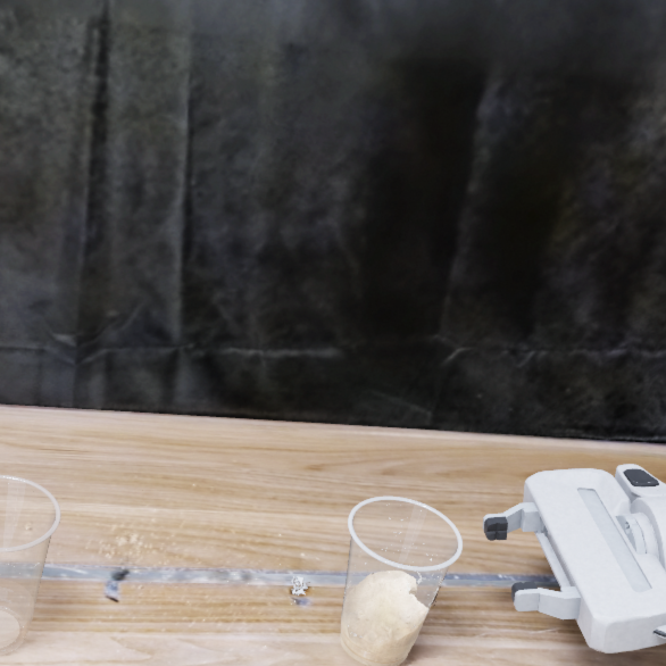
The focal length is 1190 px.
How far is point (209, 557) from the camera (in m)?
1.100
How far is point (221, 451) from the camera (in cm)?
125.3
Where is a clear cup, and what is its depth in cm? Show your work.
Position in the image: (414, 543)
Opposite edges: (394, 665), (407, 499)
Size in the image = sqrt((407 - 394)^2 + (665 - 499)^2) = 167 px
True size: about 14.0 cm
Depth = focal length * true size / size in the image = 1190 * 14.0 / 167 = 99.8 cm
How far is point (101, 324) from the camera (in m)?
1.237
